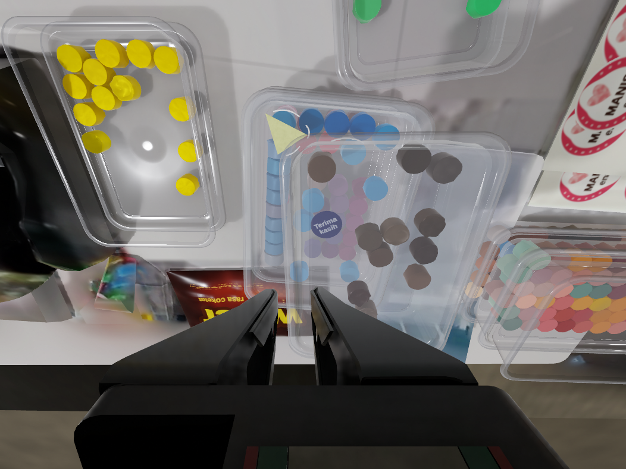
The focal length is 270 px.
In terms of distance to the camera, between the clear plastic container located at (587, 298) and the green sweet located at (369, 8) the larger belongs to the clear plastic container.
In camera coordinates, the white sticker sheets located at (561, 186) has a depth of 261 millimetres.
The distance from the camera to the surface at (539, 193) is 264 millimetres.
